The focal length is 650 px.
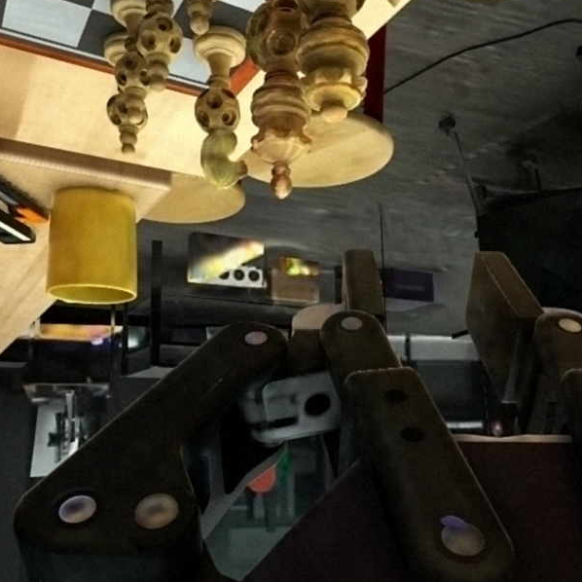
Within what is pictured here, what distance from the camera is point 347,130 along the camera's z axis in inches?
48.33

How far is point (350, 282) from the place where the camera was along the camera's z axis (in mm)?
146

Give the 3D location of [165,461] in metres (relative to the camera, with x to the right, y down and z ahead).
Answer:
(-0.017, 0.024, 0.088)

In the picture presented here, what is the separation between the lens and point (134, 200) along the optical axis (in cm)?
69.1

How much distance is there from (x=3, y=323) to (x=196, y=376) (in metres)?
1.428

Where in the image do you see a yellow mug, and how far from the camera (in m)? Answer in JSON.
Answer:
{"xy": [105, 236], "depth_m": 0.638}

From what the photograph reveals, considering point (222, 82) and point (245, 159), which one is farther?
point (245, 159)

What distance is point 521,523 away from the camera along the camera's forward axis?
8.1 centimetres

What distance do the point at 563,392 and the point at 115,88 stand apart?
44.2 cm

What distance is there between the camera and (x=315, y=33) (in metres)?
0.243

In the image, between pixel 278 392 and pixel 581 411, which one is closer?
pixel 581 411

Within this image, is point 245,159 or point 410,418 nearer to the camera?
point 410,418

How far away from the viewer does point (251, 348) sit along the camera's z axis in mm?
116

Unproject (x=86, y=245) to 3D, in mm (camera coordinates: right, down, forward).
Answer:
(-195, -42, 629)

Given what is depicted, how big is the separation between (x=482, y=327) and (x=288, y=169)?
0.489 feet

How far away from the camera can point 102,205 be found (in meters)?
0.645

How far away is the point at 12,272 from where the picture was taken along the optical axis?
0.981 m
